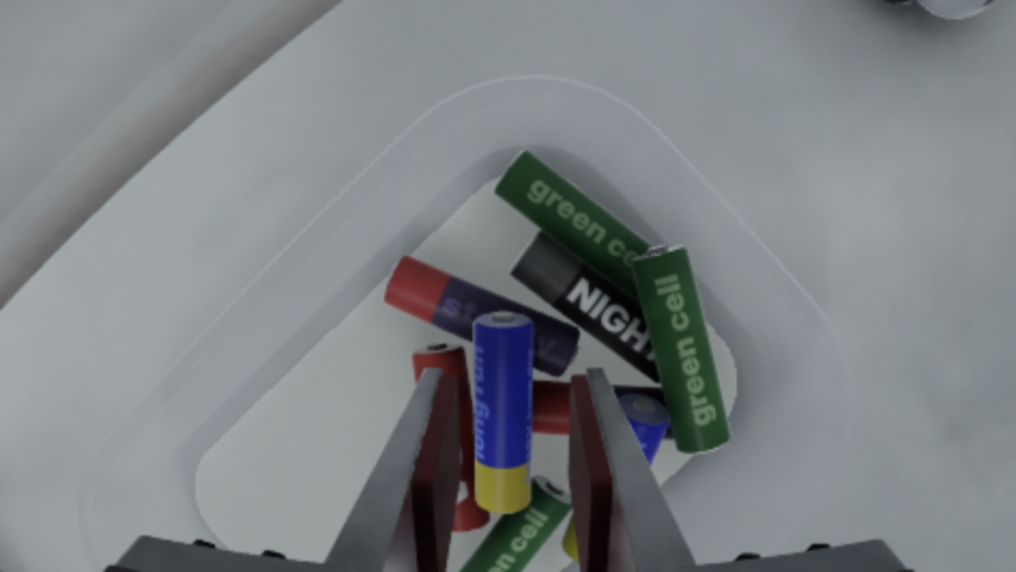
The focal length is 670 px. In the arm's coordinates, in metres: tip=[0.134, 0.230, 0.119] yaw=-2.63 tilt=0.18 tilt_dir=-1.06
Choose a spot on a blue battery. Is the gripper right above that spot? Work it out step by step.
Blue battery: pixel (510, 351)
Where the gripper would land: (515, 402)
Error right in the picture ≈ -0.001 m
Error up in the picture ≈ 0.012 m
Picture right, in the arm's axes = (cos(yaw), sin(yaw)) = (cos(-2.63), sin(-2.63)) = (-0.872, -0.490)
Picture up, in the arm's axes = (-sin(yaw), cos(yaw)) = (0.490, -0.872)
Move = error right * picture right + error up * picture up = -0.001 * (-0.872, -0.490) + 0.012 * (0.490, -0.872) = (0.007, -0.010) m
Goal = tip + move = (0.134, 0.230) + (0.007, -0.010) = (0.141, 0.220) m
Distance to move = sqrt(0.007^2 + (-0.010)^2) = 0.012 m
Lined up (within 0.02 m)? 0.012 < 0.02, so yes
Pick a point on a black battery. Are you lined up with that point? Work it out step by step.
Black battery: pixel (568, 274)
Where the gripper would land: (515, 402)
Error right in the picture ≈ 0.013 m
Error up in the picture ≈ 0.028 m
Picture right, in the arm's axes = (cos(yaw), sin(yaw)) = (cos(-2.63), sin(-2.63)) = (-0.872, -0.490)
Picture up, in the arm's axes = (-sin(yaw), cos(yaw)) = (0.490, -0.872)
Move = error right * picture right + error up * picture up = 0.013 * (-0.872, -0.490) + 0.028 * (0.490, -0.872) = (0.002, -0.031) m
Goal = tip + move = (0.134, 0.230) + (0.002, -0.031) = (0.136, 0.199) m
Distance to move = sqrt(0.002^2 + (-0.031)^2) = 0.031 m
Lined up (within 0.02 m)? 0.031 >= 0.02, so no
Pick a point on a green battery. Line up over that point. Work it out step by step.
Green battery: pixel (669, 334)
Where the gripper would land: (515, 402)
Error right in the picture ≈ 0.035 m
Error up in the picture ≈ 0.016 m
Picture right, in the arm's axes = (cos(yaw), sin(yaw)) = (cos(-2.63), sin(-2.63)) = (-0.872, -0.490)
Picture up, in the arm's axes = (-sin(yaw), cos(yaw)) = (0.490, -0.872)
Move = error right * picture right + error up * picture up = 0.035 * (-0.872, -0.490) + 0.016 * (0.490, -0.872) = (-0.023, -0.031) m
Goal = tip + move = (0.134, 0.230) + (-0.023, -0.031) = (0.111, 0.199) m
Distance to move = sqrt((-0.023)^2 + (-0.031)^2) = 0.039 m
Lined up to begin with (within 0.02 m)? 0.039 >= 0.02, so no
